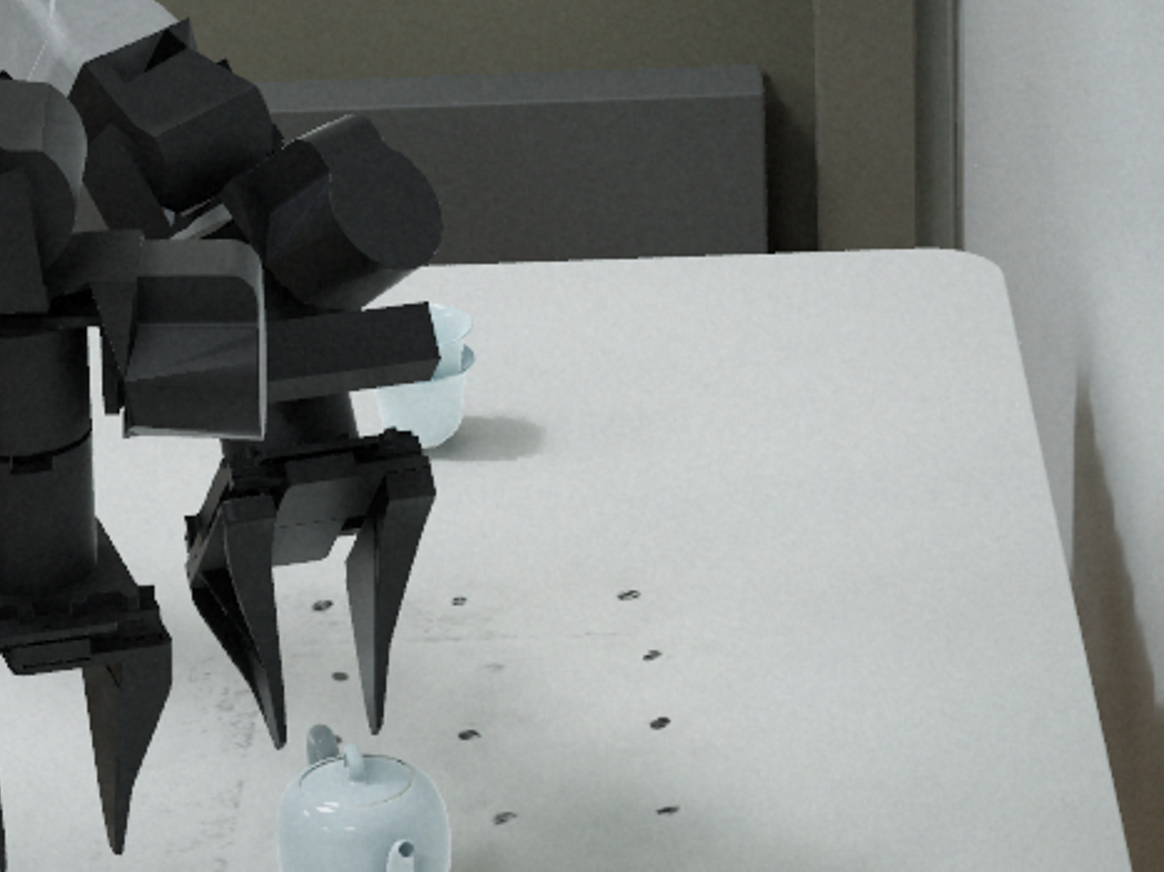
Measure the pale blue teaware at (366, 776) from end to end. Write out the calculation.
Physical span ≈ 4.4 cm
Edge pixels: (306, 776), (413, 776)
Span in pixels = 413 - 306 = 107 px
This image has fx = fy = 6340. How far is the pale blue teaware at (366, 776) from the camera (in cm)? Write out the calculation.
Distance = focal length * physical span / span in pixels = 6340 * 4.4 / 107 = 260.7 cm
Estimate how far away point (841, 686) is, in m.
2.816
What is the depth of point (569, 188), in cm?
407.1
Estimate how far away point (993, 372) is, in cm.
313.3
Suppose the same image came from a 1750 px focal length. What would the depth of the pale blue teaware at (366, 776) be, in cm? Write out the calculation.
Distance = focal length * physical span / span in pixels = 1750 * 4.4 / 107 = 72.0 cm
